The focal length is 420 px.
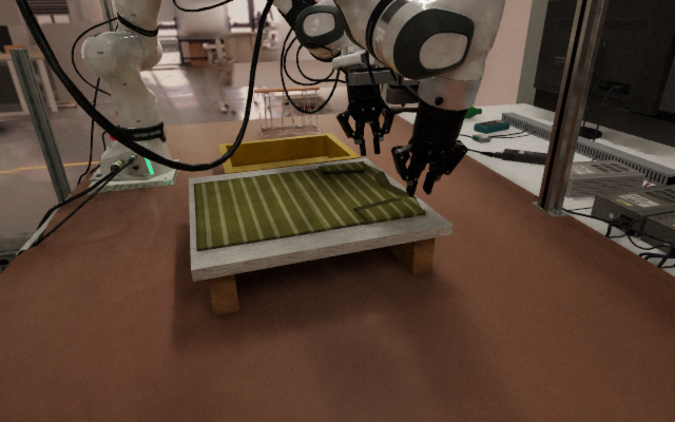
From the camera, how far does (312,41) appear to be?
35.75 inches

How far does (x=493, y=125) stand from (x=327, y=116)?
2.426 feet

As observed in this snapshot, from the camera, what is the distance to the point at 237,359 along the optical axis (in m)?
0.588

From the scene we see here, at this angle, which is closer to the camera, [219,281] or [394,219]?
[219,281]

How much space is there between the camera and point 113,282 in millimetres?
766

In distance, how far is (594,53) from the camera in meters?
0.848

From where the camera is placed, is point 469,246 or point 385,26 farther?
point 469,246

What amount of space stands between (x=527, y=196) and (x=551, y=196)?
10.9 centimetres

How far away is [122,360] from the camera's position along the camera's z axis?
0.591 meters

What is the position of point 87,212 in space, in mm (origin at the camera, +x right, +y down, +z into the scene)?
(-621, 4, 1045)

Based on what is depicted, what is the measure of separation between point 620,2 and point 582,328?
4.267 ft

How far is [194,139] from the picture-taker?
5.413 ft

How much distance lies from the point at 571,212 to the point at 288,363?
2.495ft

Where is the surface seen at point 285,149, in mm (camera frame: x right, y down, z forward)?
(-168, -199, 1358)

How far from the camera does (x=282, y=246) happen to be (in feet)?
2.173

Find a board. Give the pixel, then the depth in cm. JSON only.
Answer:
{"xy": [417, 249], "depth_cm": 74.6}

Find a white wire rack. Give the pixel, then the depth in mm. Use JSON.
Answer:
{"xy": [258, 90], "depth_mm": 1616}

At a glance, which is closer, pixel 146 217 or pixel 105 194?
pixel 146 217

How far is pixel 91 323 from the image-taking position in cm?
66.3
